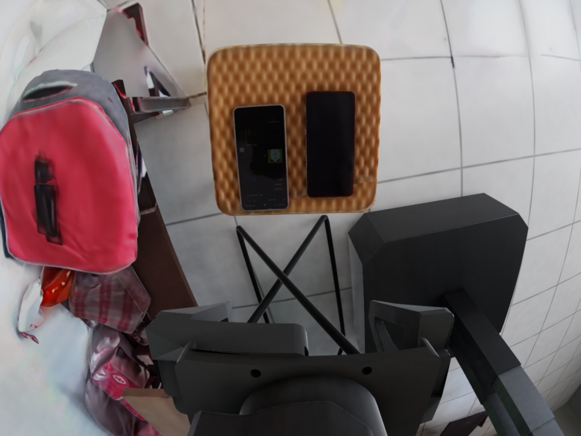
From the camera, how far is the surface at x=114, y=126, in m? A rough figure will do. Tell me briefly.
Maybe 0.38 m.
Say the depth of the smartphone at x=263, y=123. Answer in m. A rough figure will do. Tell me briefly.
0.42 m or so.
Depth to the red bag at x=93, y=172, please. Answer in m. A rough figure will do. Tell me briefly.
Estimated at 0.39 m.
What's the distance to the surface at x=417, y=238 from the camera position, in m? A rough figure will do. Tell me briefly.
It's roughly 0.75 m from the lens.
